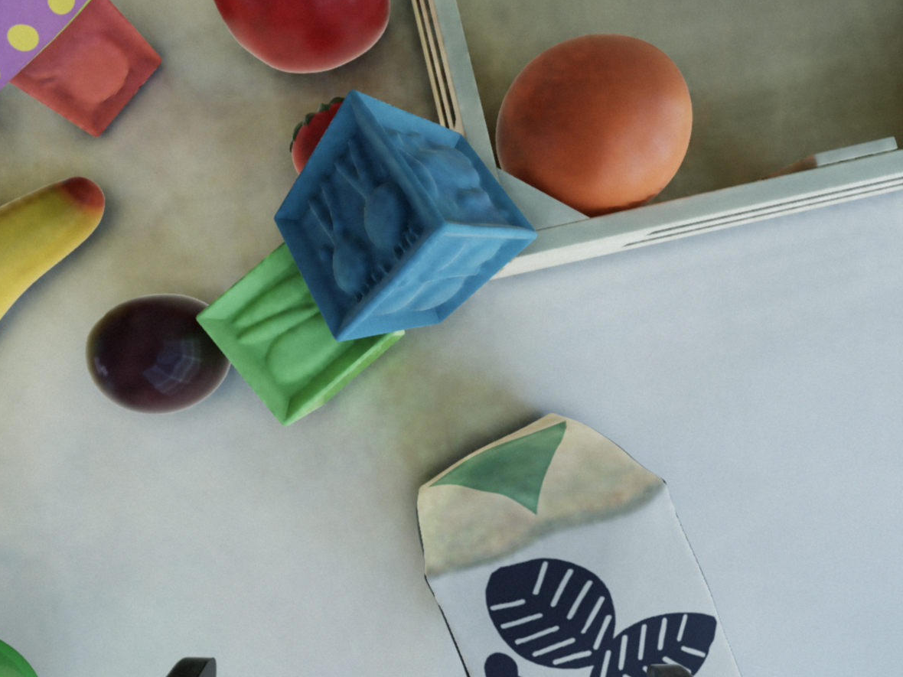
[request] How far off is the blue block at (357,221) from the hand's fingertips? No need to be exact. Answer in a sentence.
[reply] It's 11 centimeters.
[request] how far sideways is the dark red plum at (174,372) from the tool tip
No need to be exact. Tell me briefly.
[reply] Close to 10 centimeters left.
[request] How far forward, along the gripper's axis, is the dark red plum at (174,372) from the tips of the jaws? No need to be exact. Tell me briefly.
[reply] Estimated 6 centimeters.
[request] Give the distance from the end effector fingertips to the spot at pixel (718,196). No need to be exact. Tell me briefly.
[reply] My estimate: 17 centimeters.
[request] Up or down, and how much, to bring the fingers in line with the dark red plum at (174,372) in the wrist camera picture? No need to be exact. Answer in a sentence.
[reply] Go 6 centimeters up.
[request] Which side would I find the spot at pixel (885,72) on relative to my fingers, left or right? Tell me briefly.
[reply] Right, I think.
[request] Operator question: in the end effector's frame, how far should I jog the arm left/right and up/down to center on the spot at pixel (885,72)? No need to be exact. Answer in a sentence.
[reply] You'd move 23 centimeters right and 21 centimeters up.
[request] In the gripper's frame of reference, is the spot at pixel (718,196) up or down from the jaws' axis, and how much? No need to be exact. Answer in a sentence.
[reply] You'd move 13 centimeters up.
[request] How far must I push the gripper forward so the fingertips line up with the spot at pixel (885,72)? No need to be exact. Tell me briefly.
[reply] Estimated 9 centimeters.
